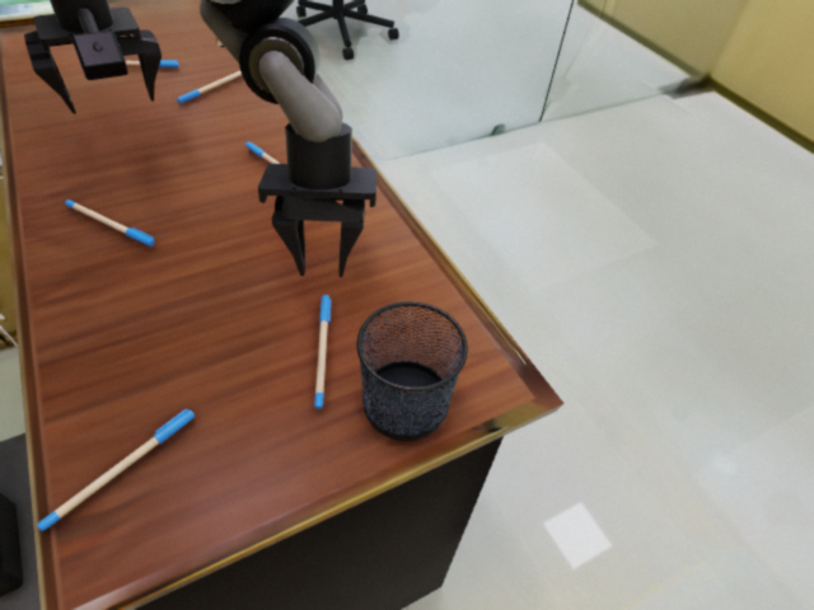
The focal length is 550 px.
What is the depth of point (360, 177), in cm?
50.7
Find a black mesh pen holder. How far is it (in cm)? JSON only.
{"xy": [401, 380], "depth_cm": 54.4}
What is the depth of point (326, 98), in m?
0.446
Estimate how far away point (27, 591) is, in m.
0.886
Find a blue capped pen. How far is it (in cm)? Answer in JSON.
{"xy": [321, 369], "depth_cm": 54.0}
